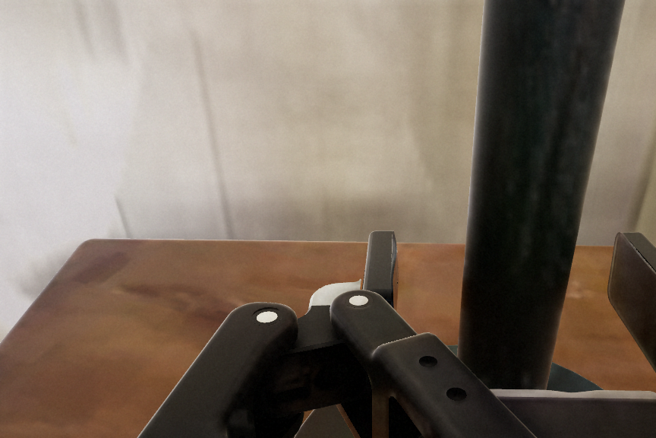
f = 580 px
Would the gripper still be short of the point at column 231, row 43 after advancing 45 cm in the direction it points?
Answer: No.
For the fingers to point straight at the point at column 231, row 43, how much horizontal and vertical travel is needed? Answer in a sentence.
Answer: Shift it 14.9 cm to the left and 3.5 cm up.
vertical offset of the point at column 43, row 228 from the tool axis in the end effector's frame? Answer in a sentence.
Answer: The gripper's vertical error to the point at column 43, row 228, expressed in its own frame, is 11.1 cm down.
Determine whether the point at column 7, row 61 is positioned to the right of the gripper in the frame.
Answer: No.
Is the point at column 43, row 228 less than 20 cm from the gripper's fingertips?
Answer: No.
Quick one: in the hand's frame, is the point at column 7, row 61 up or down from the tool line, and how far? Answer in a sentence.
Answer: It's 2.5 cm up.
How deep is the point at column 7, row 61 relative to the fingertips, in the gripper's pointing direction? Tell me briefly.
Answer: Around 25.3 cm forward.
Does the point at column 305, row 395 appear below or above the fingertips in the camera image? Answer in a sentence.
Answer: The point at column 305, row 395 appears below the fingertips in the camera image.
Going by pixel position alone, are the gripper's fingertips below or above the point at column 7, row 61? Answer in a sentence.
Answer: The gripper's fingertips appear below the point at column 7, row 61 in the picture.
